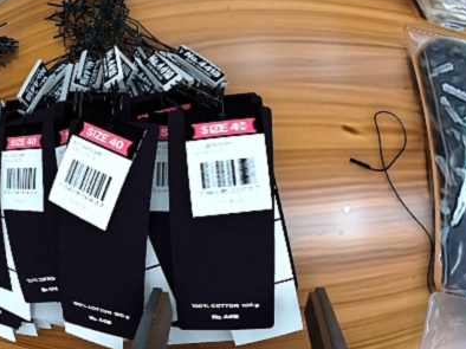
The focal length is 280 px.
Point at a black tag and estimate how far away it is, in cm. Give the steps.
Pixel: (224, 202)
Opposite edges: (168, 190), (274, 170)
Apparent size = sqrt((274 - 168)^2 + (190 - 170)^2) = 108 px
Actual size ≈ 5.0 cm
Depth = focal length * actual size / apparent size = 280 * 5.0 / 108 = 13.0 cm
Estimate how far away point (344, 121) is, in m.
0.165
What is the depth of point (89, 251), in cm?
12.1
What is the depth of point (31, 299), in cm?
12.5
